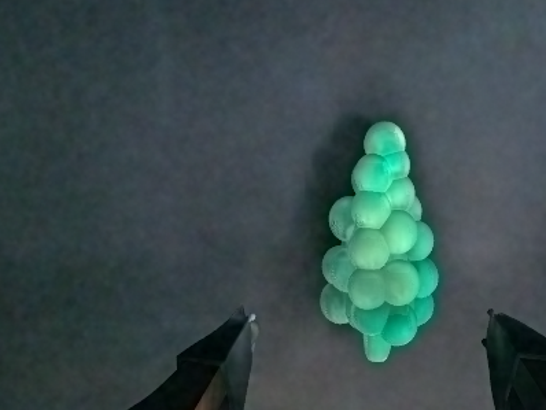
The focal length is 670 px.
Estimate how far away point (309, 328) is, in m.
0.27
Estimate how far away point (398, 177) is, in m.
0.22
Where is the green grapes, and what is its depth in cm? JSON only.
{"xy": [364, 288], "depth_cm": 21.7}
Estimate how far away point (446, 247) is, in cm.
25.9
